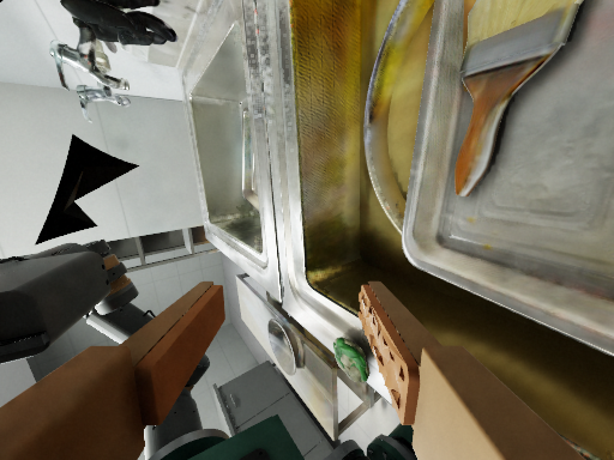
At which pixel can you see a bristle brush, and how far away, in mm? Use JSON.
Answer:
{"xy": [533, 37], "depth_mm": 177}

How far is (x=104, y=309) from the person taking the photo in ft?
1.06

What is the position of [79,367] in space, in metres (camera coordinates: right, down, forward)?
(-0.033, 0.020, 0.034)

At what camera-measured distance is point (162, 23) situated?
40.7 cm

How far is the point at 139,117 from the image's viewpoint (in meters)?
1.08

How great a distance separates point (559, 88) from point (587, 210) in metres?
0.09

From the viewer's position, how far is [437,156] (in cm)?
25.3

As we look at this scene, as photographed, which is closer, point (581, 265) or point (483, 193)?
point (581, 265)

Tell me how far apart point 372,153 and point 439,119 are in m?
0.09

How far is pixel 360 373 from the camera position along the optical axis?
10.00 inches

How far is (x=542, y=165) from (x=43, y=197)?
147.6 cm

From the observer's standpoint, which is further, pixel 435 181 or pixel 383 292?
pixel 435 181

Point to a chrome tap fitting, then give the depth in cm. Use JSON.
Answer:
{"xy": [55, 50], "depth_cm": 36.4}

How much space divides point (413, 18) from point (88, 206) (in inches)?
52.85

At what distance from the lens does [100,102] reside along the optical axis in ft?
3.28

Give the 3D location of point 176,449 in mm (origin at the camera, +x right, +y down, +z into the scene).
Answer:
(-195, 329, 350)

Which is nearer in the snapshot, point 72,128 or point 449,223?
point 449,223

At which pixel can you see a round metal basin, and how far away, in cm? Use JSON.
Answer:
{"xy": [386, 195], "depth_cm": 31.4}

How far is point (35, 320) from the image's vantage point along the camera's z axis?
0.14m

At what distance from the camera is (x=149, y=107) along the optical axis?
3.603 feet
